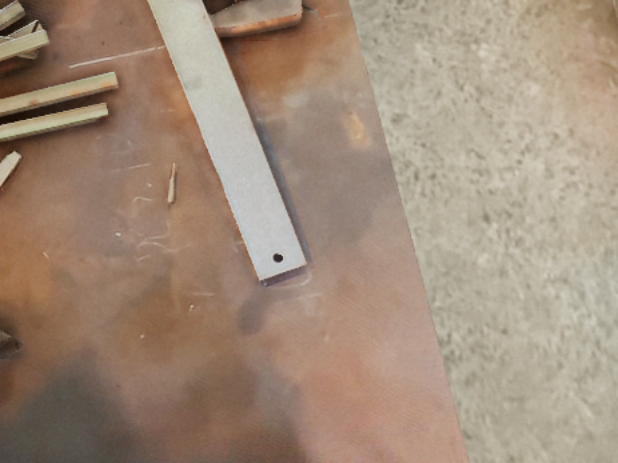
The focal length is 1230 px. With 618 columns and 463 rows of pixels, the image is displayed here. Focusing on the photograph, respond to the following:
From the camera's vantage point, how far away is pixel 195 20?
1.07m

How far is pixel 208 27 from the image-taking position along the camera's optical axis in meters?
1.07

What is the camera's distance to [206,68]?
1.06 metres

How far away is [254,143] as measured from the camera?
41.78 inches

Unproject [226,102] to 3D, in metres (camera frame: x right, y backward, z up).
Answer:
(-0.071, -1.062, 0.112)

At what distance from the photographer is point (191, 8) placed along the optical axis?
3.498 feet

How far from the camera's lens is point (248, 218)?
1.05 metres

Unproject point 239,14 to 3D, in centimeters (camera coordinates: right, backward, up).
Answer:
(-6.0, -107.1, 18.9)

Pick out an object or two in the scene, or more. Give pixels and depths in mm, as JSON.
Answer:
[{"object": "grey try square", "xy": [220, 124], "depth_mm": 1058}, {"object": "yellow handled hammer", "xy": [250, 22], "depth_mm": 1070}]

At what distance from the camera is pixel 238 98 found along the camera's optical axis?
1.06m

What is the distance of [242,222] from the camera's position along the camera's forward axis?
41.39 inches
